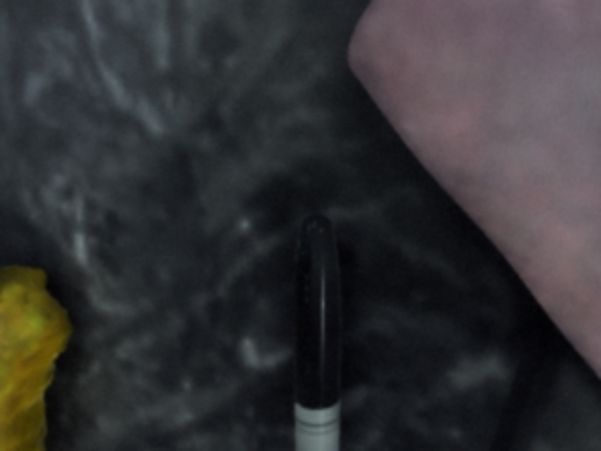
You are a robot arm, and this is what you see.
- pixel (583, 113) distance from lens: 8 centimeters
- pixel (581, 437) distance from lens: 12 centimeters
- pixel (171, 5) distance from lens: 14 centimeters
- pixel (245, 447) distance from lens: 15 centimeters
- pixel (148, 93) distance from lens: 14 centimeters
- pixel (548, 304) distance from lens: 10 centimeters
